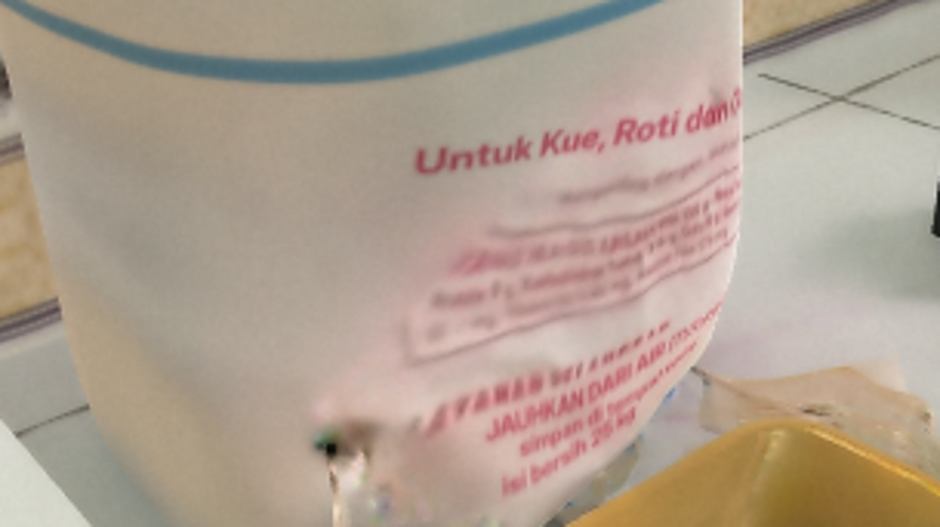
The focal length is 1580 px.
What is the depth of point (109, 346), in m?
0.671
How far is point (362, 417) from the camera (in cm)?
55.4
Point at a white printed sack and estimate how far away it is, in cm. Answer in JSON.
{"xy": [516, 174], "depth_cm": 54.6}
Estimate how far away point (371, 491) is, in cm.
56.4
